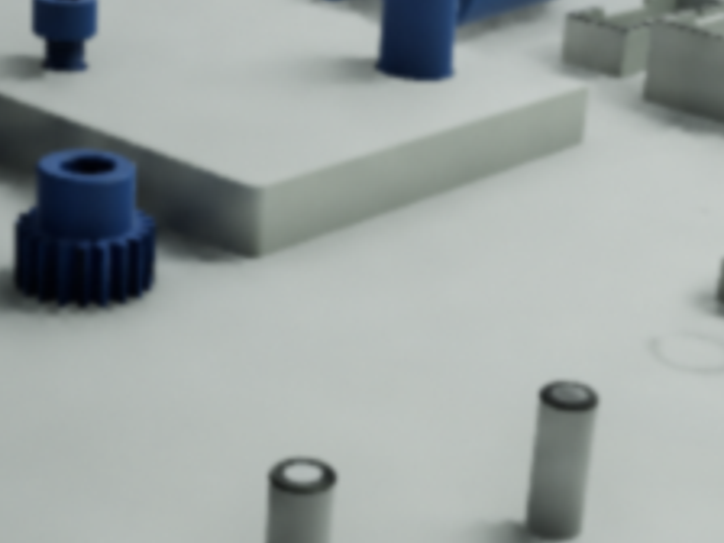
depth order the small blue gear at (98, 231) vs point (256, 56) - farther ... point (256, 56)
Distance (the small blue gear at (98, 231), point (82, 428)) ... 0.05 meters
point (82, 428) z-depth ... 0.25 meters
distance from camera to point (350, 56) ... 0.38 meters
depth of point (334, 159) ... 0.32 meters
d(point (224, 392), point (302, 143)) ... 0.08 meters
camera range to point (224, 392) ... 0.26 meters
